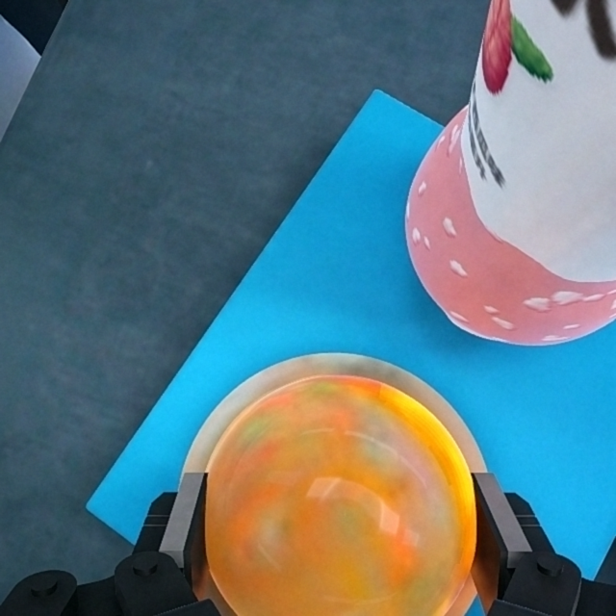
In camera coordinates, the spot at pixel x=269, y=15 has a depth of 12.4 inches.
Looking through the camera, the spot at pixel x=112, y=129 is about 11.9 inches away.
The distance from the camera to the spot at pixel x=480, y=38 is 12.3 inches.
